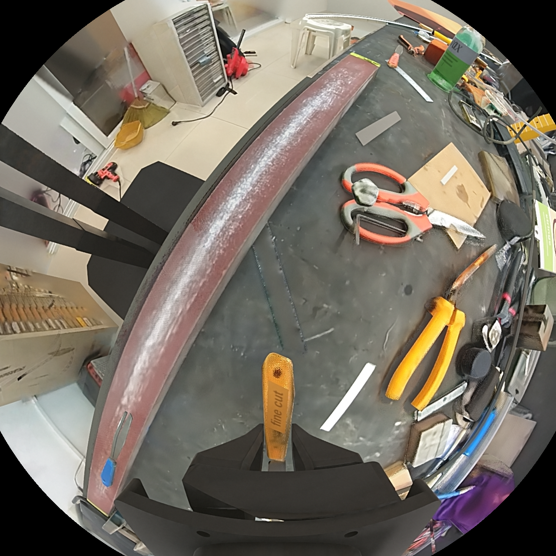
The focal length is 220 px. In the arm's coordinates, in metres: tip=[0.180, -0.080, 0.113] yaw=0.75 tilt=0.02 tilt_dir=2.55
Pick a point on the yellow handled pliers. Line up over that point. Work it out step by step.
Yellow handled pliers: at (442, 309)
Spot straight below the gripper: (278, 396)
Error right in the image ~ 0.160 m
Error up in the image ~ 0.079 m
Image right, in the arm's axes = (cos(yaw), sin(yaw)) = (cos(0.75), sin(0.75)) = (0.732, 0.682)
Image up, in the arm's axes = (-sin(yaw), cos(yaw)) = (-0.682, 0.732)
Move = error right * image right + error up * image up = 0.160 * (0.732, 0.682) + 0.079 * (-0.682, 0.732) = (0.063, 0.167) m
Target = tip + move = (0.180, -0.080) + (0.063, 0.167) = (0.243, 0.087) m
Distance to move = sqrt(0.063**2 + 0.167**2) = 0.178 m
Lined up to begin with (within 0.02 m)? 0.178 >= 0.02, so no
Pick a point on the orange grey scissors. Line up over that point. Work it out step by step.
Orange grey scissors: at (438, 219)
Spot straight below the gripper: (278, 396)
Error right in the image ~ 0.178 m
Error up in the image ~ 0.177 m
Image right, in the arm's axes = (cos(yaw), sin(yaw)) = (cos(0.75), sin(0.75)) = (0.732, 0.682)
Image up, in the arm's axes = (-sin(yaw), cos(yaw)) = (-0.682, 0.732)
Move = error right * image right + error up * image up = 0.178 * (0.732, 0.682) + 0.177 * (-0.682, 0.732) = (0.010, 0.251) m
Target = tip + move = (0.180, -0.080) + (0.010, 0.251) = (0.190, 0.171) m
Distance to move = sqrt(0.010**2 + 0.251**2) = 0.251 m
Lined up to begin with (within 0.02 m)? 0.251 >= 0.02, so no
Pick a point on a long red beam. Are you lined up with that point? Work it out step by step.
Long red beam: at (158, 348)
Spot straight below the gripper: (278, 396)
Error right in the image ~ -0.102 m
Error up in the image ~ 0.049 m
Image right, in the arm's axes = (cos(yaw), sin(yaw)) = (cos(0.75), sin(0.75)) = (0.732, 0.682)
Image up, in the arm's axes = (-sin(yaw), cos(yaw)) = (-0.682, 0.732)
Move = error right * image right + error up * image up = -0.102 * (0.732, 0.682) + 0.049 * (-0.682, 0.732) = (-0.108, -0.034) m
Target = tip + move = (0.180, -0.080) + (-0.108, -0.034) = (0.072, -0.114) m
Distance to move = sqrt((-0.108)**2 + (-0.034)**2) = 0.113 m
Lined up (within 0.02 m)? 0.113 >= 0.02, so no
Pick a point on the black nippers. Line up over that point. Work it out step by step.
Black nippers: at (509, 316)
Spot straight below the gripper: (278, 396)
Error right in the image ~ 0.293 m
Error up in the image ~ 0.061 m
Image right, in the arm's axes = (cos(yaw), sin(yaw)) = (cos(0.75), sin(0.75)) = (0.732, 0.682)
Image up, in the arm's axes = (-sin(yaw), cos(yaw)) = (-0.682, 0.732)
Move = error right * image right + error up * image up = 0.293 * (0.732, 0.682) + 0.061 * (-0.682, 0.732) = (0.173, 0.244) m
Target = tip + move = (0.180, -0.080) + (0.173, 0.244) = (0.353, 0.164) m
Distance to move = sqrt(0.173**2 + 0.244**2) = 0.299 m
Lined up to begin with (within 0.02 m)? 0.299 >= 0.02, so no
